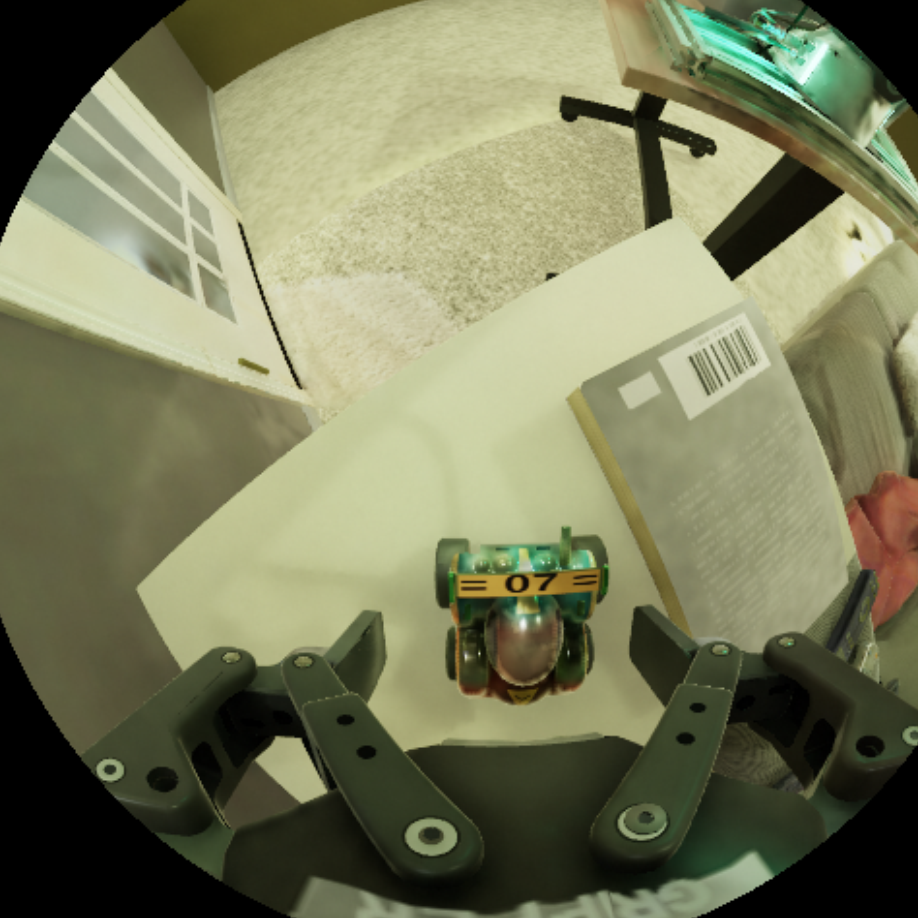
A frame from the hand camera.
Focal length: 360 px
**Question:** my fingertips and the spot at [283, 537], less than 17 cm apart? Yes or no?
**Answer:** Yes.

**Question:** does the gripper's pointing line pass within 2.9 cm of the spot at [399, 601]
Yes or no?
**Answer:** No.

**Question:** Which gripper-frame move puts the fingers right at the spot at [388, 558]? Roughly is fine.
**Answer:** 5 cm to the left, 2 cm up, 3 cm forward.

**Question:** Teleop check — nudging the hand 6.6 cm forward, would it still be short of the spot at [399, 601]? Yes or no?
**Answer:** No.

